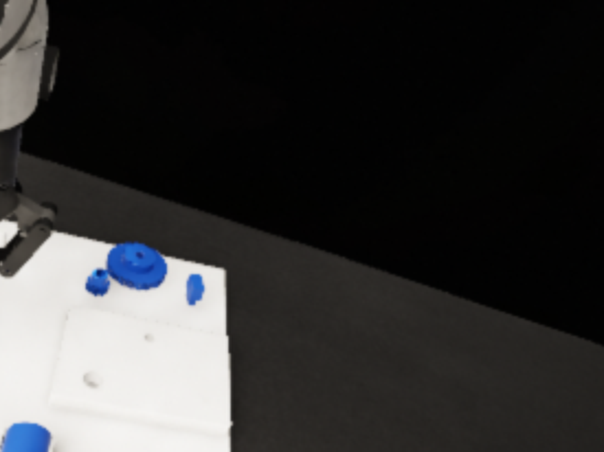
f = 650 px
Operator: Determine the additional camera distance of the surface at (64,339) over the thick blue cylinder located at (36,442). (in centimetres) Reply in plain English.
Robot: Roughly 10.4 cm farther from the camera.
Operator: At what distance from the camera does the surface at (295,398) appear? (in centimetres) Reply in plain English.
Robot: Looks like 60.7 cm.
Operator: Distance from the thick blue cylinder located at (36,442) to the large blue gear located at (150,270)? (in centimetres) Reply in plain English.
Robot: Approximately 24.3 cm.
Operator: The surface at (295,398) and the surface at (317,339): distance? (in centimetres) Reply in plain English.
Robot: I get 9.2 cm.
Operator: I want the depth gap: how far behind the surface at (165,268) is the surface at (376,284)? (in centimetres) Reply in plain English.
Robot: That's about 14.9 cm.
